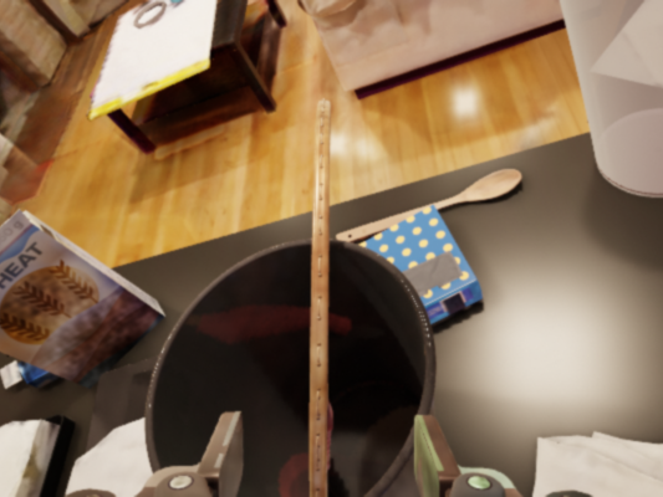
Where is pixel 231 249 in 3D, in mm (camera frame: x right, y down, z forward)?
(-188, 1, 955)

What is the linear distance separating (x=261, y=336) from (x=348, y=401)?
0.180 m

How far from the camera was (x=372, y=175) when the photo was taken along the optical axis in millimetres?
1984

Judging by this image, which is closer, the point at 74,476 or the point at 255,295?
the point at 255,295

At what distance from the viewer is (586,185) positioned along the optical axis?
741 mm

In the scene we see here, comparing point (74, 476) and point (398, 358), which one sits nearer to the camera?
point (398, 358)

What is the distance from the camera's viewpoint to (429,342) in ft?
1.333

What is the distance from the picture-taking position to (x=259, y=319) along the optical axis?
58.1 cm

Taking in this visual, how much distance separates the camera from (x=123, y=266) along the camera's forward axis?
1.051m

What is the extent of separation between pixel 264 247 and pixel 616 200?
565 mm

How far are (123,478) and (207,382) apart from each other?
0.811 feet

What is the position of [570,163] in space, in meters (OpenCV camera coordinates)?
(0.362, -0.129, 0.773)

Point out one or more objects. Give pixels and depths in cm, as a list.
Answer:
- tall food carton (14,291): 74.0 cm
- racket (319,262): 21.9 cm
- black tray (54,482): 80.2 cm

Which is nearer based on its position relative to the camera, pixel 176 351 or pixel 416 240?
pixel 176 351

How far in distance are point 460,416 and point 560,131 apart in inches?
56.18

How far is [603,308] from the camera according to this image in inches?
25.11

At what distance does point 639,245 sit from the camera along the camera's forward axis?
26.14 inches

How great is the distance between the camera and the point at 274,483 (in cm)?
55.9
